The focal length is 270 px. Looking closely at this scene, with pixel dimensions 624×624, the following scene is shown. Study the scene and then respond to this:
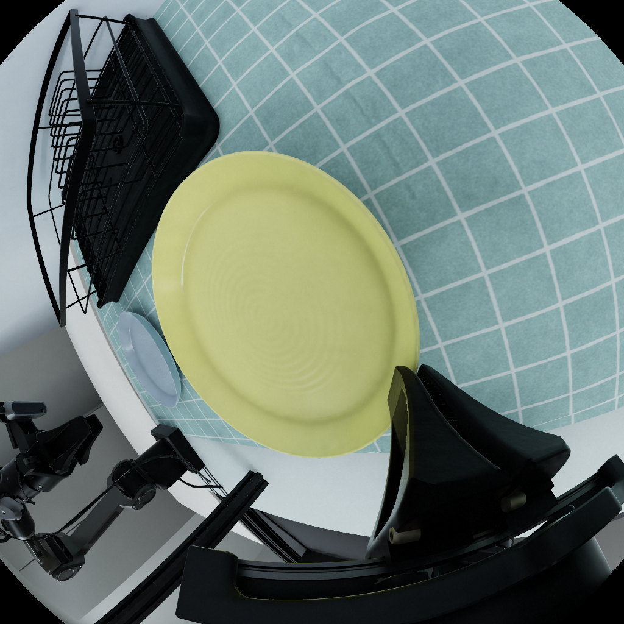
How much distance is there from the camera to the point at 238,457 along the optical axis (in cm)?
41.7

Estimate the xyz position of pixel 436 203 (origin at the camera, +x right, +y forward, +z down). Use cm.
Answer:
(7.9, 15.4, -6.9)

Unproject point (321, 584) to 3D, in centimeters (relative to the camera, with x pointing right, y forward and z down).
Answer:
(0.2, 4.0, 6.2)

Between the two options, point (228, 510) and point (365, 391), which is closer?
point (365, 391)

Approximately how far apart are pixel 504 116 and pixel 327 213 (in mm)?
135

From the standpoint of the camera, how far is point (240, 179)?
0.133 meters

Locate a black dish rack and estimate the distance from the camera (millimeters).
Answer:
[86,110], 103 millimeters

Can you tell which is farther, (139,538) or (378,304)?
(139,538)

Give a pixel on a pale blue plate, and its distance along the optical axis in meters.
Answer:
[148,351], 0.426 meters

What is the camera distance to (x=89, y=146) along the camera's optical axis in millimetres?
120

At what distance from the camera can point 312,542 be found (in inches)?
20.37

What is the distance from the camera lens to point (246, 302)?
0.553ft

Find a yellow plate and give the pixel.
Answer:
[326, 281]

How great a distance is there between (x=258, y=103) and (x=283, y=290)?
0.542 ft

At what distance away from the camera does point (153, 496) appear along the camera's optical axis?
0.426 m

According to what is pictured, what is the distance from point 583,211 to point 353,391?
19.0 cm

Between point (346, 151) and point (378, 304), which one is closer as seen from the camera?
point (378, 304)

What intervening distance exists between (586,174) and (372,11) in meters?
0.184

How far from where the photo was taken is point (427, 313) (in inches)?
7.23

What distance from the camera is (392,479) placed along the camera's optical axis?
0.082 meters
